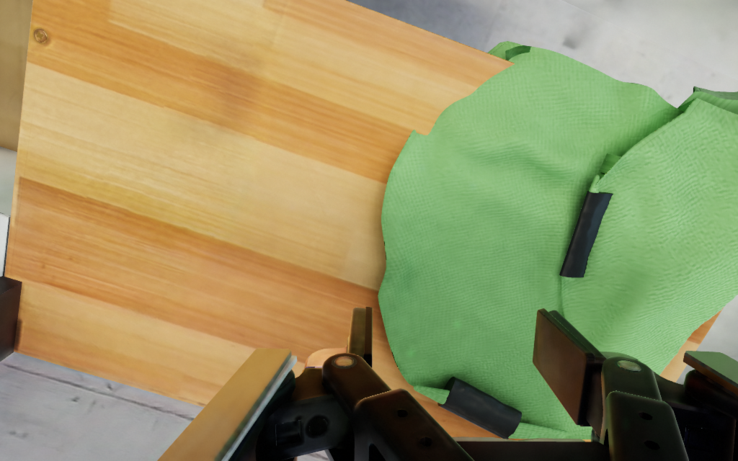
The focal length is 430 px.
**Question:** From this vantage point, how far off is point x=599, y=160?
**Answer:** About 21.8 cm

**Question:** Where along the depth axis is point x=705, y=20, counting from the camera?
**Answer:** About 72.3 cm

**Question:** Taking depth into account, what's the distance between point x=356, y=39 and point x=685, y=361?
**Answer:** About 18.3 cm

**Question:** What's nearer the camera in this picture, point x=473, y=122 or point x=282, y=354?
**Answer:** Point x=282, y=354

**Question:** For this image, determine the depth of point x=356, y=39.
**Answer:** About 21.0 cm

